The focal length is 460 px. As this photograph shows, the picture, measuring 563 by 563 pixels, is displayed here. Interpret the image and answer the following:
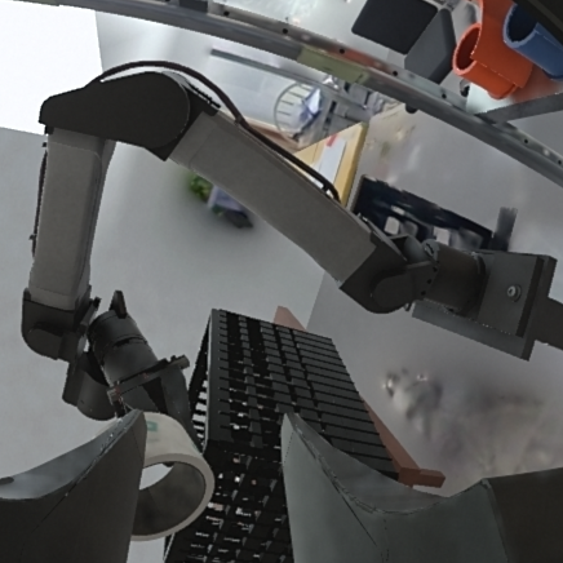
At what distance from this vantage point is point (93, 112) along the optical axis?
1.080ft

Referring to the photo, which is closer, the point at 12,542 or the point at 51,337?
the point at 12,542

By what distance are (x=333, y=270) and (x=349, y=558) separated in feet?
1.18

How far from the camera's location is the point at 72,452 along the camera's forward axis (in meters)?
0.09

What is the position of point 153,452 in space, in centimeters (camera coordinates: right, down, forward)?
(-8.6, 11.5, 28.7)

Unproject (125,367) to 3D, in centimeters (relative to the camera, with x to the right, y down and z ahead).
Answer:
(-14.9, 8.2, 41.8)

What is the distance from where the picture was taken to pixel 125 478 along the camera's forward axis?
0.11 meters

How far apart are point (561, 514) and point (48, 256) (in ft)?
1.46

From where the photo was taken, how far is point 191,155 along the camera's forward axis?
0.36m

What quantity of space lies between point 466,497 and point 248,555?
695mm

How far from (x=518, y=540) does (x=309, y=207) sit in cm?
38.0

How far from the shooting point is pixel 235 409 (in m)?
0.62

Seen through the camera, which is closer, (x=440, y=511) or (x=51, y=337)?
(x=440, y=511)

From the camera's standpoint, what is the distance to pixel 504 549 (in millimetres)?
32

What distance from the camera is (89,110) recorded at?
0.33m

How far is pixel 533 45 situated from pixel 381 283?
28.2 cm

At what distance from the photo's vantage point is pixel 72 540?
71 millimetres

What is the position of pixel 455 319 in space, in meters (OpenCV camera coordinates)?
(0.196, 0.040, 0.494)

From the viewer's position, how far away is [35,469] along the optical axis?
0.257 ft

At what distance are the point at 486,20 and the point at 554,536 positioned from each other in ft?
1.77
